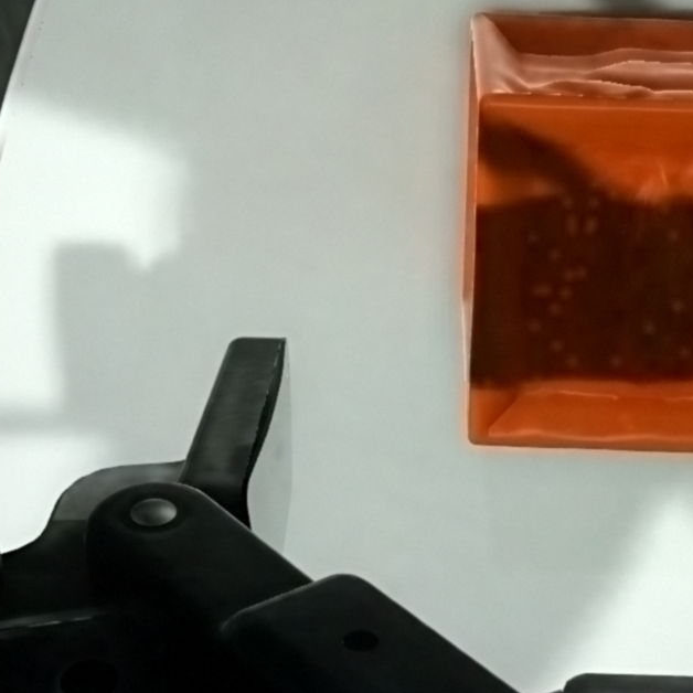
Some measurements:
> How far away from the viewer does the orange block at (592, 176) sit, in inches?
7.3in
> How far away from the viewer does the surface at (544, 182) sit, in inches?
7.4in
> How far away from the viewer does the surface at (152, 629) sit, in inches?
4.3in
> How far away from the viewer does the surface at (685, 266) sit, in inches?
7.5in
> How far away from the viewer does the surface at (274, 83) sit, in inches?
9.2in
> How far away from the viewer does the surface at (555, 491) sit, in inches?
10.5in
